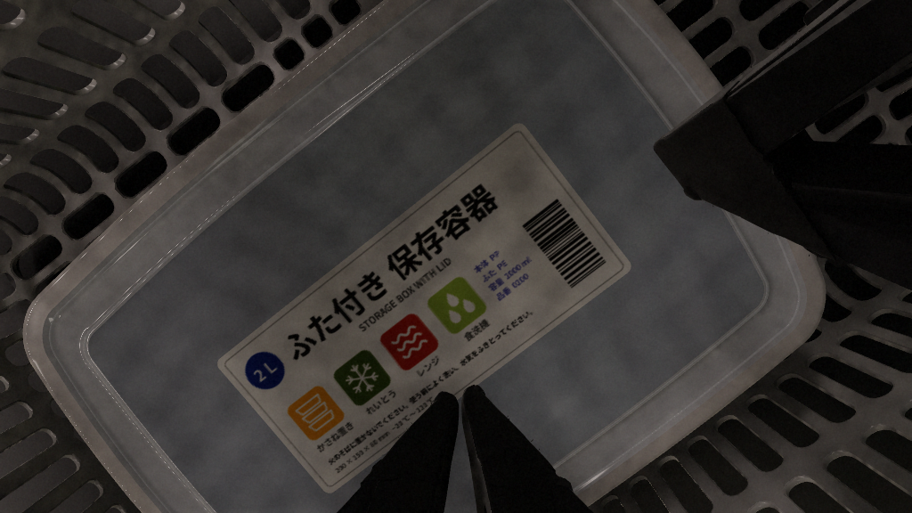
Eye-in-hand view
Query: Where's the grey basket at 20,152 relative to the claw, left or right?
Result: Left, that's it.
Query: Where's the point at 615,166 relative to the claw, left or right?
Result: Right, that's it.
Query: Where's the point at 134,219 relative to the claw, left or right?
Result: Left, that's it.
Query: Along the approach direction, how far must the gripper still advance to reach the grey basket at 20,152?
Result: Approx. 0.115 m.
Query: What's the forward offset of the point at 615,166 from the fingertips along the tool axis?
Result: About 0.062 m.
Query: Does the point at 472,183 lie closer than 0.036 m to the tips of the claw? True or false?
Result: False.
